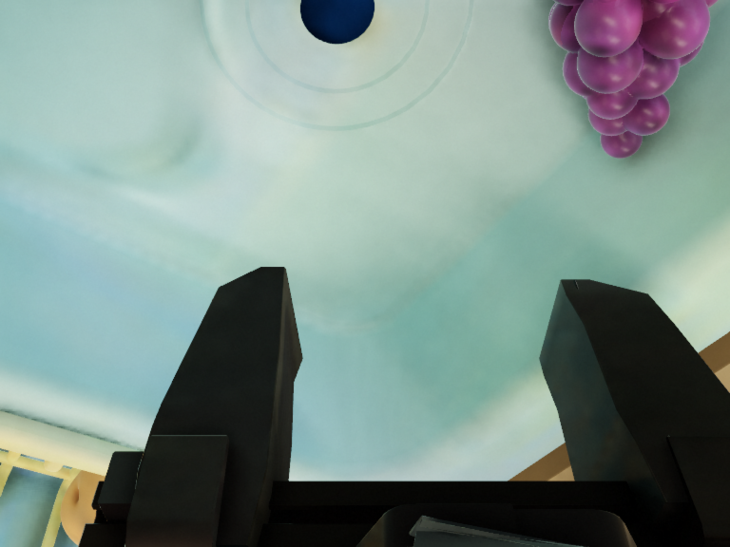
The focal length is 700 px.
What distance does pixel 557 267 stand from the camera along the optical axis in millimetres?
187

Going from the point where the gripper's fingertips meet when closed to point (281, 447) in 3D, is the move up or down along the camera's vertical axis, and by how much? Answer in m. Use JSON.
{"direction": "down", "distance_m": 0.020}

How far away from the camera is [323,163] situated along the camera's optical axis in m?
0.20

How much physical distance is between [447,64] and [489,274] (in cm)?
6.3

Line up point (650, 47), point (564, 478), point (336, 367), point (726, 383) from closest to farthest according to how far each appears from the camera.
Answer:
1. point (650, 47)
2. point (336, 367)
3. point (726, 383)
4. point (564, 478)

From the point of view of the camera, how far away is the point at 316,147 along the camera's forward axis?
196 mm

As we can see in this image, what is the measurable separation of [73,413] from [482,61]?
13.9 cm

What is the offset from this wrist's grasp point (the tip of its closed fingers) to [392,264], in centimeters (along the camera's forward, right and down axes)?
(9.8, -0.2, -1.0)

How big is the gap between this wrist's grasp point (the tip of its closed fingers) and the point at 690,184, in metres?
0.08

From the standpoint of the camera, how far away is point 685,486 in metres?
0.09

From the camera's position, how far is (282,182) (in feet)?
0.67

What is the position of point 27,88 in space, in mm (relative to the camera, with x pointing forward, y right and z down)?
(179, -86, -47)

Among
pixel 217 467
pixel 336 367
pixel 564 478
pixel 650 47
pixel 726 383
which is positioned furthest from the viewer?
pixel 564 478

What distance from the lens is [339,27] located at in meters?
0.20

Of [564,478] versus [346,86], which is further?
[564,478]

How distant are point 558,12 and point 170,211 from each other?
121mm

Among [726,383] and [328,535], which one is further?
[726,383]

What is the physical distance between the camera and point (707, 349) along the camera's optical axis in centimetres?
37.1

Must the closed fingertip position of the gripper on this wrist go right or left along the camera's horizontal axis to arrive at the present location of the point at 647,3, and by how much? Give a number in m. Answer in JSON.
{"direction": "right", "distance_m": 0.044}

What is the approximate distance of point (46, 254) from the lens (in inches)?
7.72

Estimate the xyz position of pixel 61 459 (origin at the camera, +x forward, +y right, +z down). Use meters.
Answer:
(0.179, -0.078, 0.048)

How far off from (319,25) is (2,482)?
211 mm

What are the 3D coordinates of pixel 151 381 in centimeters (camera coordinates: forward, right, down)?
(19.2, -5.9, 3.0)

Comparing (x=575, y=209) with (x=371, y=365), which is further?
(x=371, y=365)

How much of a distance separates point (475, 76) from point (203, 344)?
11.3 cm

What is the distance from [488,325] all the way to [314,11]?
3.95 inches

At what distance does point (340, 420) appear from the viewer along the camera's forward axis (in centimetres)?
22.2
